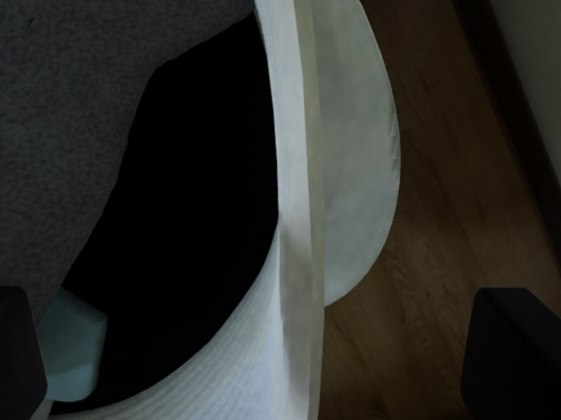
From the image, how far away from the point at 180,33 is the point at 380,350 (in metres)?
0.892

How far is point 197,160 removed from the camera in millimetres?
217

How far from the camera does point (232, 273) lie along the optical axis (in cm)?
21.8

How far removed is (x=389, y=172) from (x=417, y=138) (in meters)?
0.454

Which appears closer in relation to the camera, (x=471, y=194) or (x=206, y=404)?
(x=206, y=404)

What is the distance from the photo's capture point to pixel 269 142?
0.653ft

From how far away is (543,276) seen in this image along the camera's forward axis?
0.853 meters

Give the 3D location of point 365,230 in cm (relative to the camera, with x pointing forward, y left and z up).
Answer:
(42.7, -9.2, -2.2)

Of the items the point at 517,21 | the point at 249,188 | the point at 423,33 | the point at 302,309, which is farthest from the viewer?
the point at 423,33

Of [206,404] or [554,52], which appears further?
[554,52]

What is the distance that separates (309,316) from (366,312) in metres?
0.883

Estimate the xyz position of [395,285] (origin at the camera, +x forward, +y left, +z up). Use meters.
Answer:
(0.880, -0.254, -0.167)

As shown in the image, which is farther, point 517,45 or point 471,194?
point 471,194

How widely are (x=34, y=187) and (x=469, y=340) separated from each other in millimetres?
143

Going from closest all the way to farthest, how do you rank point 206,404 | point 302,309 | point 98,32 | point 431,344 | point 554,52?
point 302,309, point 98,32, point 206,404, point 554,52, point 431,344

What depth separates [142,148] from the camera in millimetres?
223

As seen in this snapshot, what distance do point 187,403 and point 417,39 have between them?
80.0cm

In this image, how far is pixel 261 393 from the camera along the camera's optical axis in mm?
123

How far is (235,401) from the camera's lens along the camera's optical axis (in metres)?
0.161

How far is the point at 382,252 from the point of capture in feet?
2.853

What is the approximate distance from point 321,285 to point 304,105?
0.027 metres

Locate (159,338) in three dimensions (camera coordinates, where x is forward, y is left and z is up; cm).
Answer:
(23.9, 7.2, -7.6)

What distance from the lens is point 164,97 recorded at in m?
0.220
